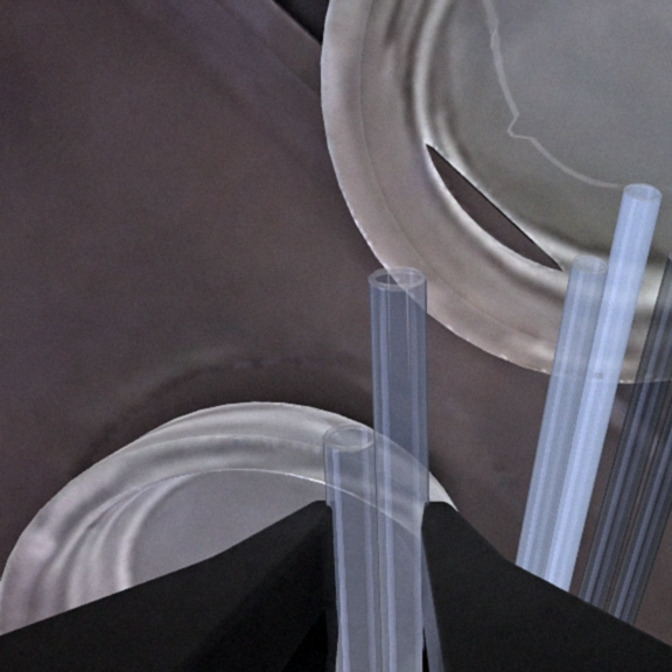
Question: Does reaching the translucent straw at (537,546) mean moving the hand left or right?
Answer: Right

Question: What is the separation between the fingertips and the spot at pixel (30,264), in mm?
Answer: 122 mm

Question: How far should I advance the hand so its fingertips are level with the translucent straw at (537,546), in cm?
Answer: 6.6 cm

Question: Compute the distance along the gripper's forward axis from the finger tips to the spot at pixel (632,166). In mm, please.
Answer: 89 mm

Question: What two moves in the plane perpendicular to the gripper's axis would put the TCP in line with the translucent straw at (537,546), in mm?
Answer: Right by 25 mm / down by 42 mm

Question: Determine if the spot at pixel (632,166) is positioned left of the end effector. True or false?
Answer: False

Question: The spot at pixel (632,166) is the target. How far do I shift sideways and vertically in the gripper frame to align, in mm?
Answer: Right by 43 mm / up by 28 mm

